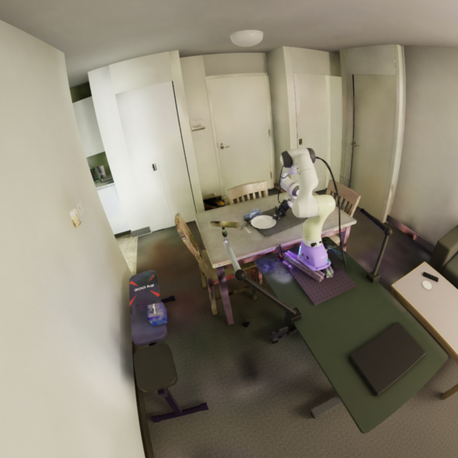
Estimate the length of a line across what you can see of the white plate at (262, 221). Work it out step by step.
Actual size ~ 19.7 cm
Edges: (251, 222), (275, 222)
Size in the image = 275 - 251 = 24 px
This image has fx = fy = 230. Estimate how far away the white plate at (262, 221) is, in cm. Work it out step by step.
Distance from the camera = focal length * actual size / size in the image = 230 * 19.7 / 24 = 188.8 cm
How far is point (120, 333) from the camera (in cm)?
150.8
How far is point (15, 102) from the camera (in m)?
0.64
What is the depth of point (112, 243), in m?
1.99
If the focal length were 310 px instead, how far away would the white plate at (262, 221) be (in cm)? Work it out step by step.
Distance from the camera = focal length * actual size / size in the image = 310 * 19.7 / 24 = 254.5 cm
